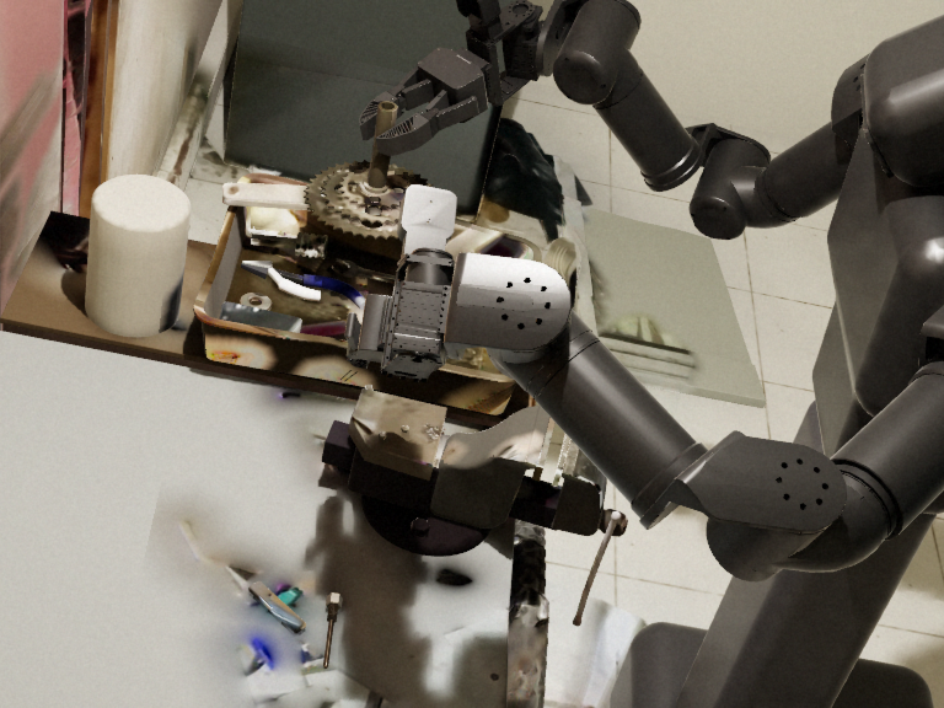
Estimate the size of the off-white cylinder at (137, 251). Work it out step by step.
Real size ≈ 18.6 cm
Endpoints: (132, 336), (142, 174)
Apparent size = √((142 - 132)² + (336 - 174)²) = 162 px
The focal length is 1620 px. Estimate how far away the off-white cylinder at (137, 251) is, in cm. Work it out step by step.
Distance = focal length · real size / apparent size = 1620 · 18.6 / 162 = 186.0 cm
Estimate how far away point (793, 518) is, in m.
1.268
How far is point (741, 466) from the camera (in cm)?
127.6
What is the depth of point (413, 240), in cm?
145.3
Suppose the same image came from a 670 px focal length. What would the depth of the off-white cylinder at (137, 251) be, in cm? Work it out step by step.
Distance = focal length · real size / apparent size = 670 · 18.6 / 162 = 76.9 cm
